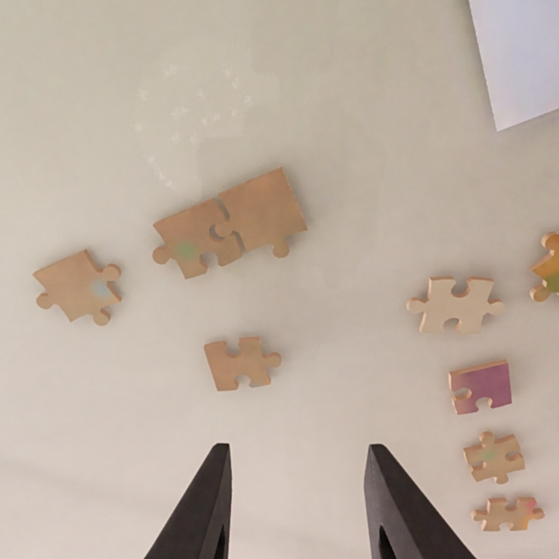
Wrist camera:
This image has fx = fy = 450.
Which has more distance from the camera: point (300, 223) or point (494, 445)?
point (494, 445)
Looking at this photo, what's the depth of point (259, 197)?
4.4in
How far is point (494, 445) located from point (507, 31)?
5.0in
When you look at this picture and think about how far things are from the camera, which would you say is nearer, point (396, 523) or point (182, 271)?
point (396, 523)
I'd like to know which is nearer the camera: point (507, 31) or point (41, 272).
point (507, 31)
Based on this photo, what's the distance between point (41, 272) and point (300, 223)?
2.8in
